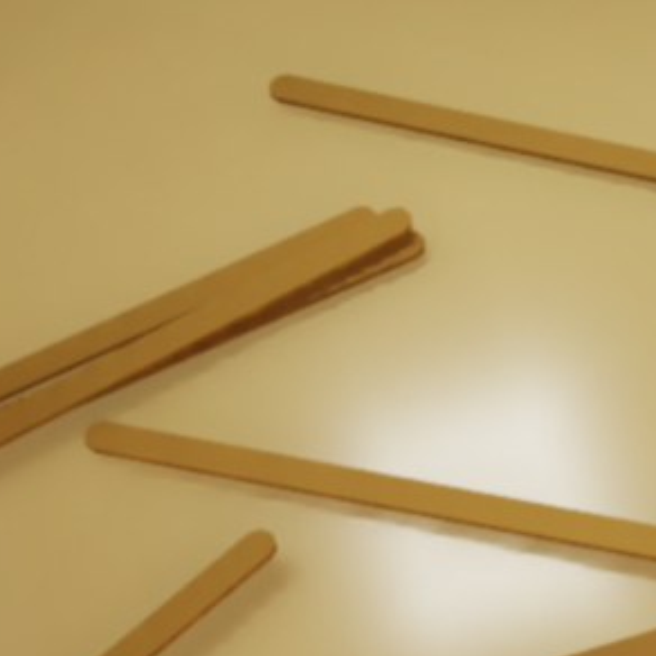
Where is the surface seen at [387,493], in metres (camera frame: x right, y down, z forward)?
(0.009, 0.024, 0.282)

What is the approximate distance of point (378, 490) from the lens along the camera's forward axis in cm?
28.2

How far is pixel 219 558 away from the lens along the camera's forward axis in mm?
278

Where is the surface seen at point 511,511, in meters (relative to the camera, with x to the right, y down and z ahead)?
(0.026, 0.026, 0.277)

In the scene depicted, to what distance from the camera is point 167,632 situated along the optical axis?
273mm

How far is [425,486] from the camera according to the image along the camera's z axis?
0.923 ft

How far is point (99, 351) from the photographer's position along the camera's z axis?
0.992 ft

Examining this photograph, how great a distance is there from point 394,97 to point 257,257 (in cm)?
3.6

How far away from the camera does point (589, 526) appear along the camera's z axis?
10.78 inches

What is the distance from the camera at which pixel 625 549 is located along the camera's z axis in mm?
271

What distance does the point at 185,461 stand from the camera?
0.290 meters

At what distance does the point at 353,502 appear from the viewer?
28.3 cm

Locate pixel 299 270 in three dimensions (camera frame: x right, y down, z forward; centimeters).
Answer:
(-0.4, -0.9, 30.2)
